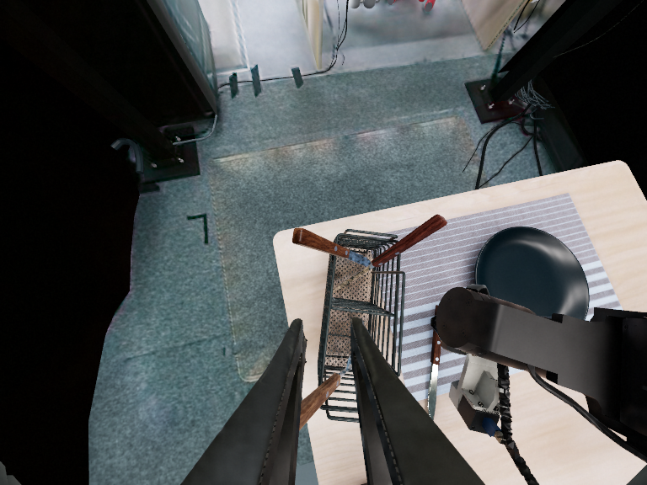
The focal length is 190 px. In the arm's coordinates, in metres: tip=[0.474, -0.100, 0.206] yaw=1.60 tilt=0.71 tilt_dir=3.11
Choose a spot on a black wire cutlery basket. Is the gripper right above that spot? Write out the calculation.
Black wire cutlery basket: at (329, 305)
Going straight down, the gripper lands at: (318, 290)
Error right in the picture: about 0.011 m
Error up in the picture: about -0.008 m
Picture right, in the arm's axes = (cos(yaw), sin(yaw)) = (cos(1.60), sin(1.60)) = (-0.029, 1.000)
Picture up, in the arm's axes = (-sin(yaw), cos(yaw)) = (-1.000, -0.029)
Move = error right * picture right + error up * picture up = 0.011 * (-0.029, 1.000) + (-0.008) * (-1.000, -0.029) = (0.008, 0.011) m
Goal = tip + move = (0.474, -0.100) + (0.008, 0.011) = (0.482, -0.089) m
Length of the move = sqrt(0.008^2 + 0.011^2) = 0.014 m
Lined up (within 0.02 m)? 0.014 < 0.02, so yes
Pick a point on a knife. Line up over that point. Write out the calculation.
Knife: at (435, 342)
Going straight down, the gripper lands at: (318, 290)
Error right in the picture: about 0.202 m
Error up in the picture: about -0.093 m
Picture right, in the arm's axes = (cos(yaw), sin(yaw)) = (cos(1.60), sin(1.60)) = (-0.029, 1.000)
Picture up, in the arm's axes = (-sin(yaw), cos(yaw)) = (-1.000, -0.029)
Move = error right * picture right + error up * picture up = 0.202 * (-0.029, 1.000) + (-0.093) * (-1.000, -0.029) = (0.087, 0.205) m
Goal = tip + move = (0.474, -0.100) + (0.087, 0.205) = (0.561, 0.105) m
Length of the move = sqrt(0.087^2 + 0.205^2) = 0.223 m
Lined up already (within 0.02 m)? 0.223 >= 0.02, so no
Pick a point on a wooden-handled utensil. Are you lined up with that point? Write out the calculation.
Wooden-handled utensil: at (307, 402)
Going straight down, the gripper lands at: (318, 290)
Error right in the picture: about -0.015 m
Error up in the picture: about -0.088 m
Picture right, in the arm's axes = (cos(yaw), sin(yaw)) = (cos(1.60), sin(1.60)) = (-0.029, 1.000)
Picture up, in the arm's axes = (-sin(yaw), cos(yaw)) = (-1.000, -0.029)
Move = error right * picture right + error up * picture up = -0.015 * (-0.029, 1.000) + (-0.088) * (-1.000, -0.029) = (0.088, -0.012) m
Goal = tip + move = (0.474, -0.100) + (0.088, -0.012) = (0.562, -0.112) m
Length of the move = sqrt(0.088^2 + (-0.012)^2) = 0.089 m
Lined up (within 0.02 m)? 0.089 >= 0.02, so no
